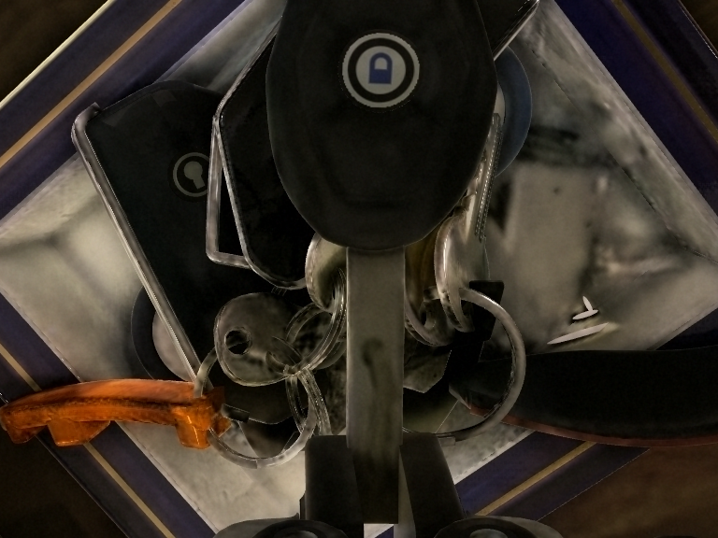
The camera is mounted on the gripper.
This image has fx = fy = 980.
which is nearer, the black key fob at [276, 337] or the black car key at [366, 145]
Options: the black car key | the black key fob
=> the black car key
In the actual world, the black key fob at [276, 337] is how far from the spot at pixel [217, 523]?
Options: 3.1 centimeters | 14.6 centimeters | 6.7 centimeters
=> 6.7 centimeters
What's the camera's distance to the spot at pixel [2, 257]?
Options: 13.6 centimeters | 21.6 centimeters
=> 21.6 centimeters
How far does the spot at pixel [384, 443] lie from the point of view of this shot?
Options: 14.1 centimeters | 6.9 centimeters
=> 14.1 centimeters
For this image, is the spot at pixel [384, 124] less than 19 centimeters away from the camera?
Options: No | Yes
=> Yes
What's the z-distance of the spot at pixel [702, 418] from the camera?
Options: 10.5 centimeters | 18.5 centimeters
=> 18.5 centimeters
